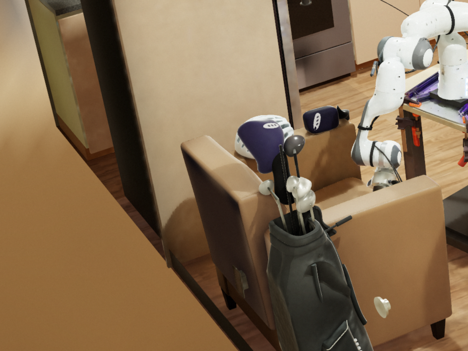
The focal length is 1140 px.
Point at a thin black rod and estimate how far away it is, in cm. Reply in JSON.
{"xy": [284, 165], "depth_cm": 388.9}
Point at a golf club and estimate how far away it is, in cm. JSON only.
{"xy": [310, 200], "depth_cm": 387.9}
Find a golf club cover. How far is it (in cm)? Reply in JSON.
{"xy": [332, 116], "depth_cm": 465.4}
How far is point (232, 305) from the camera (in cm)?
486.1
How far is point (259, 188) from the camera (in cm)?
396.7
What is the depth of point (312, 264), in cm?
386.0
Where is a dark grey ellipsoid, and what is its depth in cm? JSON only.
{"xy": [297, 146], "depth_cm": 393.4}
